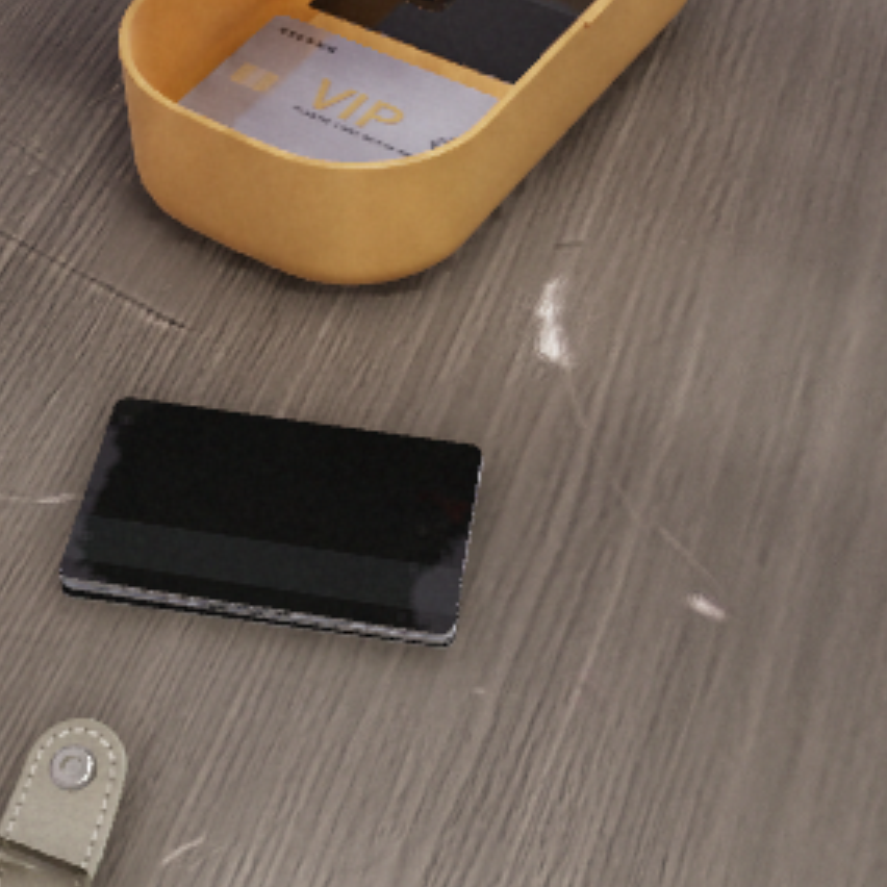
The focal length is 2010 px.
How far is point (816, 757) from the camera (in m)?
0.402
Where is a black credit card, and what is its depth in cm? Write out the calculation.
Position in the image: (407, 513)
Opposite edges: (87, 484), (467, 542)
Span in pixels = √((467 - 87)² + (542 - 484)²) = 384 px
True span ≈ 8.5 cm
Depth = focal length · true span / span in pixels = 2010 · 8.5 / 384 = 44.5 cm
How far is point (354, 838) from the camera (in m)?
0.391
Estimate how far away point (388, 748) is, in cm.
40.6
